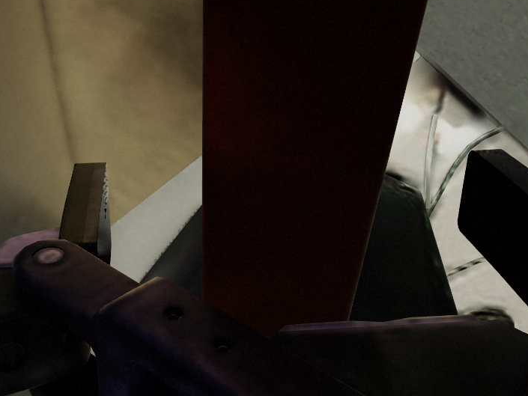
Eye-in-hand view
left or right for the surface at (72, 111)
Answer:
left
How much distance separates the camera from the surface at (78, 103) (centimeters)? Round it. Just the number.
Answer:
45
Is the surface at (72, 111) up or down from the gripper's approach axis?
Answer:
down
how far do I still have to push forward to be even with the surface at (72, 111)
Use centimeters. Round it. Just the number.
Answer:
28
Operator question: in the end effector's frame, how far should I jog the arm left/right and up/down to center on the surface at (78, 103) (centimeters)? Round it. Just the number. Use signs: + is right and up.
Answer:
(-7, -7)
